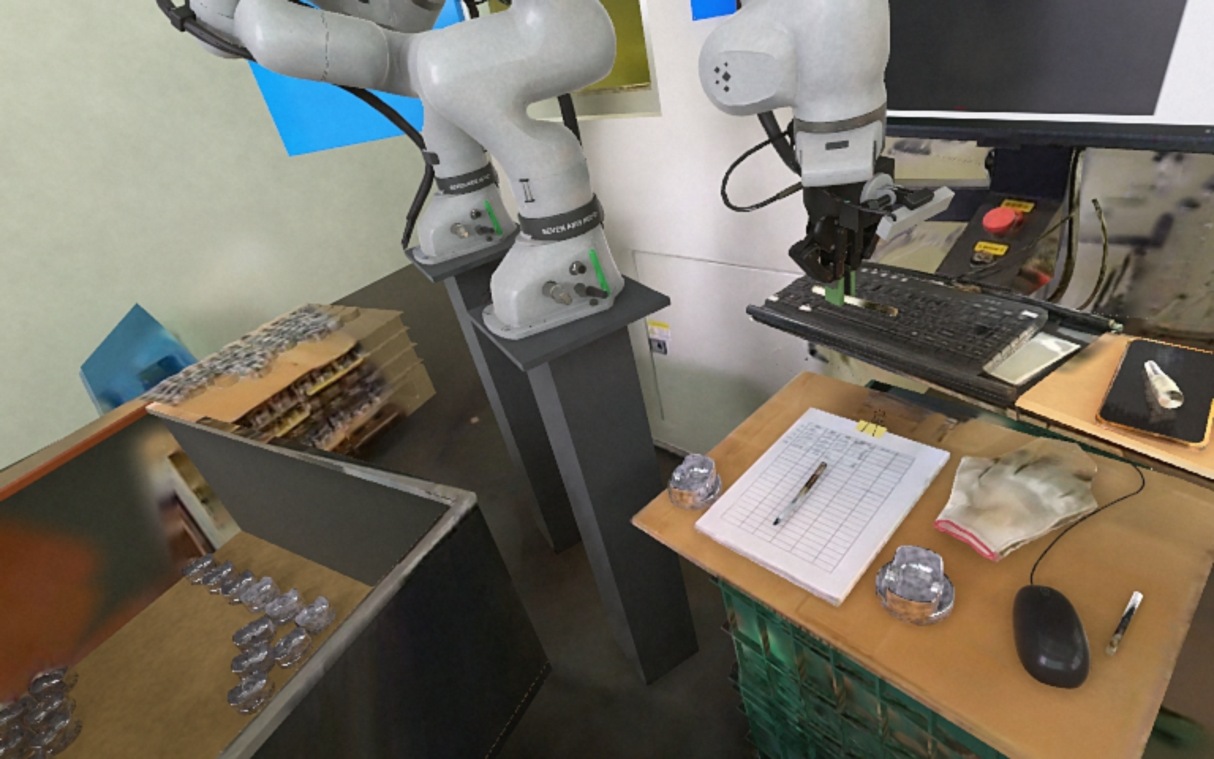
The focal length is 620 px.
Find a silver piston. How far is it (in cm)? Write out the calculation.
Position in the image: (701, 483)
Opposite edges: (669, 482), (720, 482)
Apparent size = 720 - 669 = 51 px
Actual size ≈ 7.7 cm
Distance from the camera = focal length · actual size / apparent size = 620 · 7.7 / 51 = 93.6 cm
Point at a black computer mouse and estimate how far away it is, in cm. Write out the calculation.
Position in the image: (1064, 653)
Opposite edges: (1037, 585), (1062, 687)
Apparent size = √((1062 - 1037)² + (687 - 585)²) = 105 px
Actual size ≈ 10.1 cm
Distance from the camera = focal length · actual size / apparent size = 620 · 10.1 / 105 = 59.6 cm
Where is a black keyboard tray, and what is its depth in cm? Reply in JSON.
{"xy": [1007, 396], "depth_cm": 64.2}
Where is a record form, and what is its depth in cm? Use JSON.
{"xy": [885, 486], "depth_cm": 83.6}
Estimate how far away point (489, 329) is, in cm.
92.8
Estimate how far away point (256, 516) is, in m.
1.633
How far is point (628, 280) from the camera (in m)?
0.971
